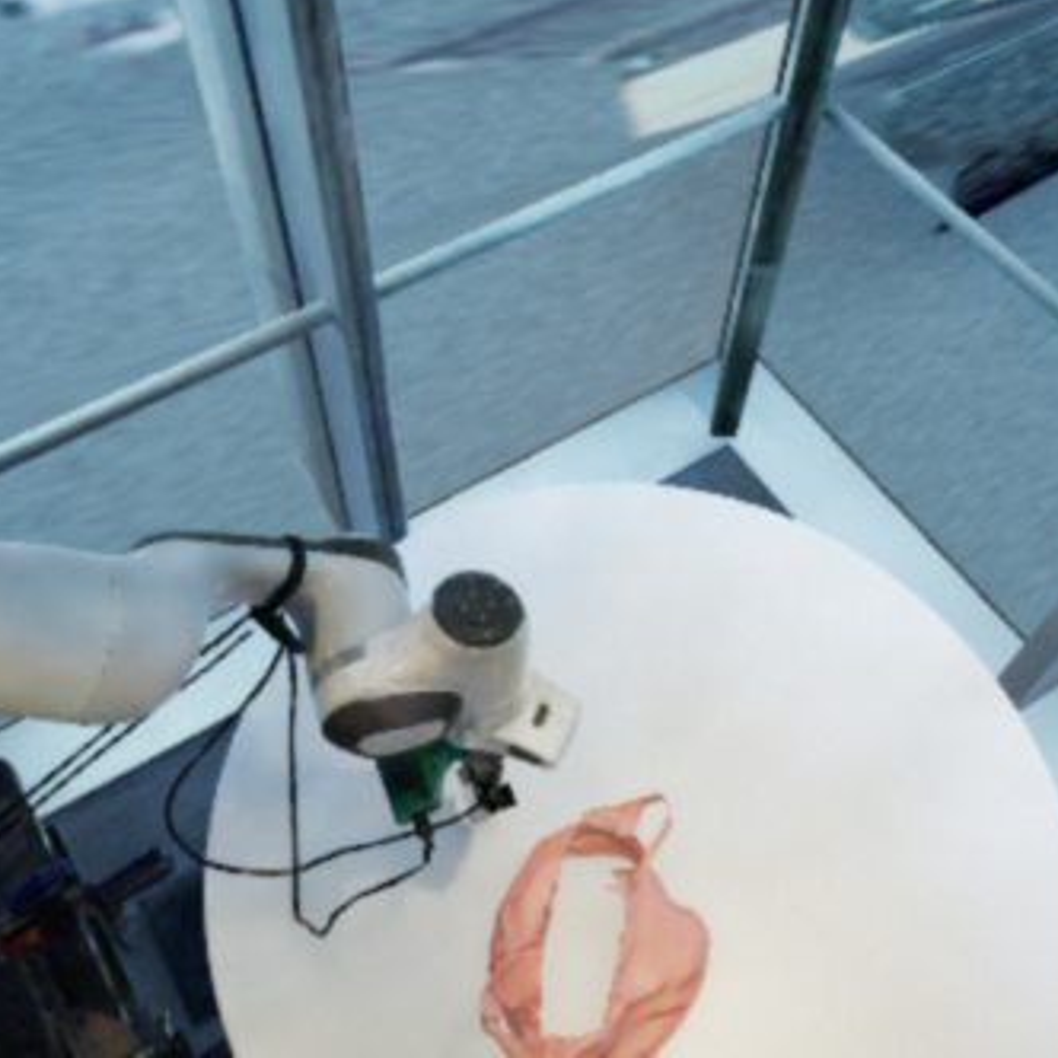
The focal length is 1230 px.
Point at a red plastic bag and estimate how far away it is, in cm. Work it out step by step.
Pixel: (673, 951)
Edges: (494, 925), (704, 925)
Span in the image = 704 - 494 = 210 px
Actual span ~ 21.0 cm
Distance from the camera = focal length * actual span / span in the image = 1230 * 21.0 / 210 = 123.0 cm
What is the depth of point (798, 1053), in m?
1.18
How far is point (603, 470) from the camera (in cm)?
281.8
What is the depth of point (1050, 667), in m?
2.23
